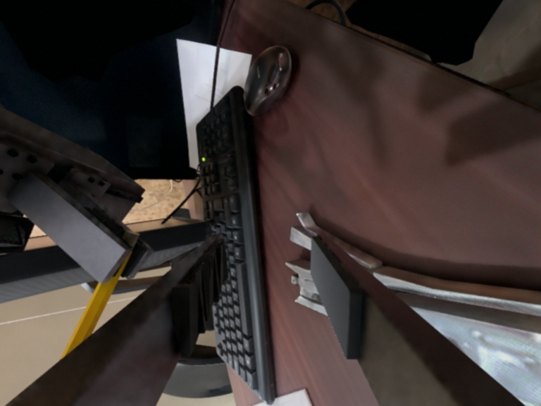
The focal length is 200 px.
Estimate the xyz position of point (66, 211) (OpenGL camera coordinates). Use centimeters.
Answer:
(-11.1, -0.4, -11.1)

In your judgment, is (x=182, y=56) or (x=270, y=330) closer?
(x=270, y=330)

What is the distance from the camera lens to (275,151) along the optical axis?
256 millimetres

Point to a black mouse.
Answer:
(270, 82)

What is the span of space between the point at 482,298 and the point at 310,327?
164mm

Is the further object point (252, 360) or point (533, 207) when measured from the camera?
point (252, 360)

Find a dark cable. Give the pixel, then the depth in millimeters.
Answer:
[228, 10], 316 millimeters

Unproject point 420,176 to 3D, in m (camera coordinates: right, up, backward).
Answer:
(0.093, 0.016, -0.126)

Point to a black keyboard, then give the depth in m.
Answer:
(221, 187), 0.342 m

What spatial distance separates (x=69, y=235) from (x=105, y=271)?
0.03 metres

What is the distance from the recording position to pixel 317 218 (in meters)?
0.20

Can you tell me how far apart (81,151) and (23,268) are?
12.5 centimetres

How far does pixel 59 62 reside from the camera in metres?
0.01

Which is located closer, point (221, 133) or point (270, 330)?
point (270, 330)

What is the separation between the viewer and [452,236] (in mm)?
115

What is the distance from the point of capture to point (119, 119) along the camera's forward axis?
0.42 m

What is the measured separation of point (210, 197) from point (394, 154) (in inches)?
12.10

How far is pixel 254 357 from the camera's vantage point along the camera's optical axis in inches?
11.56

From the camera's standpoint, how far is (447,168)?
0.12 meters

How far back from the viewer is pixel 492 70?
1.960 ft
